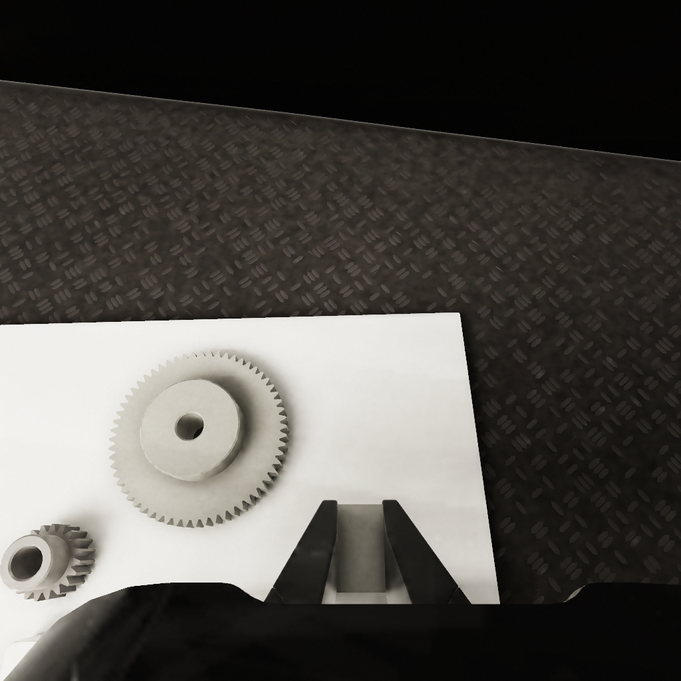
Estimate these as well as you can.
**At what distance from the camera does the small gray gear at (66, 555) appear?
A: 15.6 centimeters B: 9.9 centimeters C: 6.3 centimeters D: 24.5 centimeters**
A: 15.6 centimeters

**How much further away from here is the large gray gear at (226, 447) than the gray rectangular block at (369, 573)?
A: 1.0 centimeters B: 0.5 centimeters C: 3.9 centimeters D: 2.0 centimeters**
C: 3.9 centimeters

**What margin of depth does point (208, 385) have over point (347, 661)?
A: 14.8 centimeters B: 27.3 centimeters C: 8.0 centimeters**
A: 14.8 centimeters

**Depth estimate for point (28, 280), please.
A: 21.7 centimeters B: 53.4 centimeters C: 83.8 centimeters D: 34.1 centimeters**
A: 21.7 centimeters

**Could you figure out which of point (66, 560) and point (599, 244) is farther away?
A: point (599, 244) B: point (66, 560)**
A: point (599, 244)

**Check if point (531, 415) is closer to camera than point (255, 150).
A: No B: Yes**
B: Yes

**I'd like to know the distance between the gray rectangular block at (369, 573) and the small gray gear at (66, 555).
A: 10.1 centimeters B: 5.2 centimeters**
A: 10.1 centimeters

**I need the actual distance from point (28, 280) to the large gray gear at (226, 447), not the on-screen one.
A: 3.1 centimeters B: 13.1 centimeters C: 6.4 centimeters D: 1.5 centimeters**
B: 13.1 centimeters

